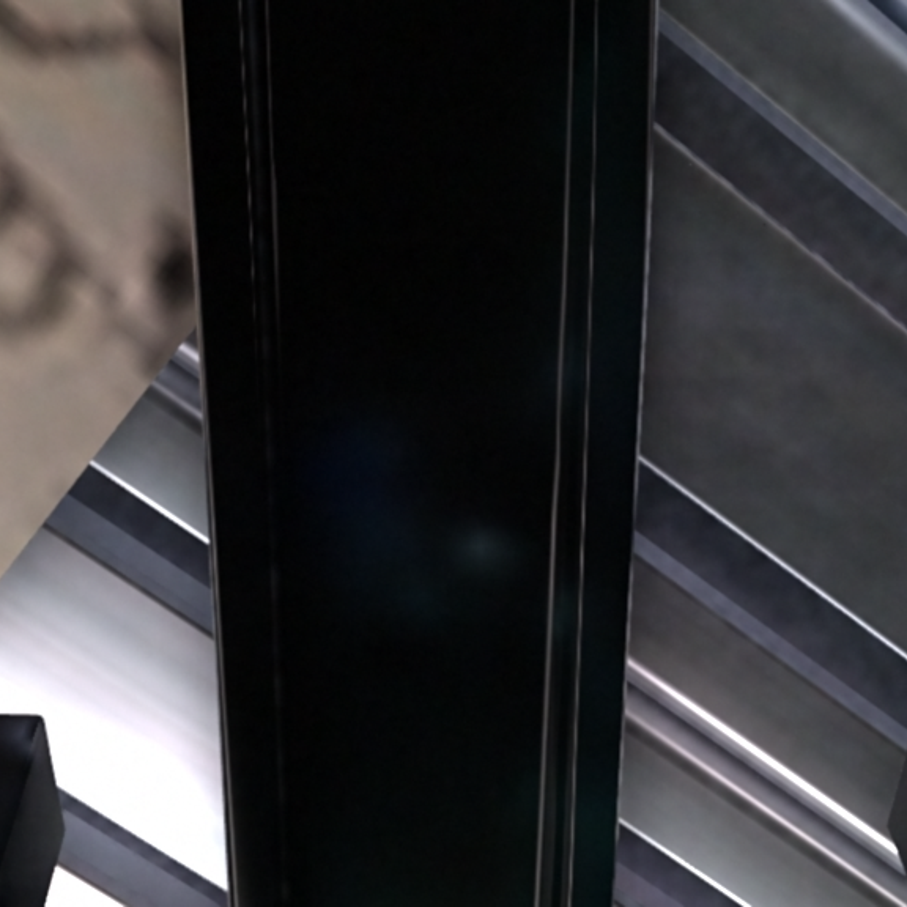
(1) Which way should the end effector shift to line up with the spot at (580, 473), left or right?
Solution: right
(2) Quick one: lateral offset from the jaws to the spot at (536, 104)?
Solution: right by 7mm
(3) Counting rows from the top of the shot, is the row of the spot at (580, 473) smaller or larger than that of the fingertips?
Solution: smaller
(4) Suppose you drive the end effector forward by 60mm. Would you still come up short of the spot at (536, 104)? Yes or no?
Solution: no
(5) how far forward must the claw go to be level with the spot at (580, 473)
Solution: 25mm
